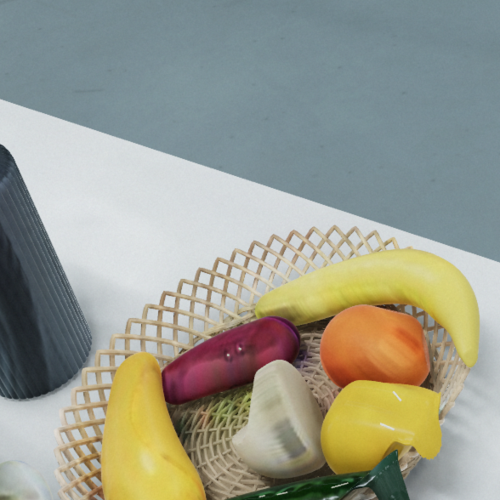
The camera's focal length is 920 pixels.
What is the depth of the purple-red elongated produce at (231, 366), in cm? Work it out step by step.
Actual size ≈ 4.3 cm
Endpoints: (219, 333), (239, 386)
Size in pixels = √((239 − 219)² + (386 − 333)²) = 57 px
Distance from the camera = focal length × actual size / size in pixels = 920 × 4.3 / 57 = 69.4 cm
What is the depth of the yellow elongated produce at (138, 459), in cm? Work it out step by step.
Actual size ≈ 5.6 cm
Endpoints: (101, 474), (181, 444)
Size in pixels = √((181 − 101)² + (474 − 444)²) = 85 px
Distance from the camera = focal length × actual size / size in pixels = 920 × 5.6 / 85 = 60.6 cm
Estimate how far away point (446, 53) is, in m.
2.346
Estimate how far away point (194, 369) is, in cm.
67.7
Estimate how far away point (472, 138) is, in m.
2.081
